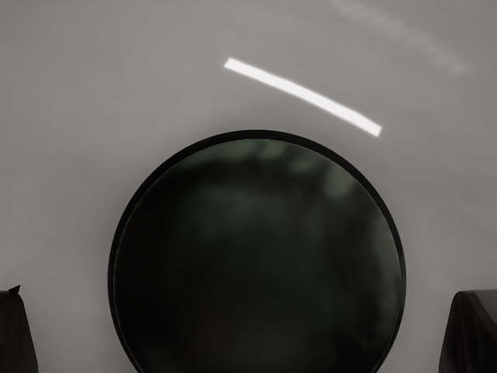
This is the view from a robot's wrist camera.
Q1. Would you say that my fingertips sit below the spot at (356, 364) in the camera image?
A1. No.

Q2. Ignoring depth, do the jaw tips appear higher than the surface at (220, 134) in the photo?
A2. No.

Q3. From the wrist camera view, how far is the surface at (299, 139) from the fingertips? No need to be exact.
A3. My estimate: 3 centimeters.

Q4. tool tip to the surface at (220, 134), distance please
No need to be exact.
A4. That's about 3 centimeters.

